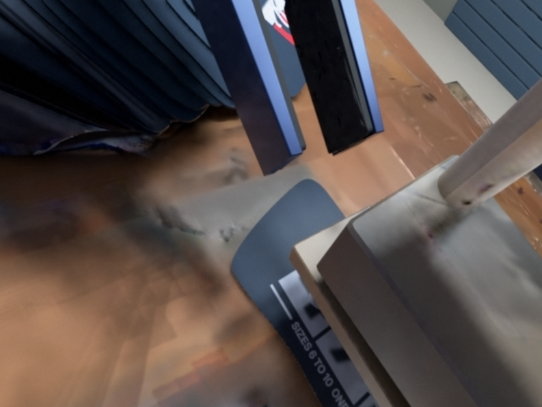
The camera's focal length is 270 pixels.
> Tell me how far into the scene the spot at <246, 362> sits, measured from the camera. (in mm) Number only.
130
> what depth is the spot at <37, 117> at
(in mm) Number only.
175
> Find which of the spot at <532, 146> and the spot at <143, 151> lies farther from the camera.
spot at <143, 151>
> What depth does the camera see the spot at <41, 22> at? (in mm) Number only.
184
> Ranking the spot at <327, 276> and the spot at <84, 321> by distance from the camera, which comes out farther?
spot at <84, 321>
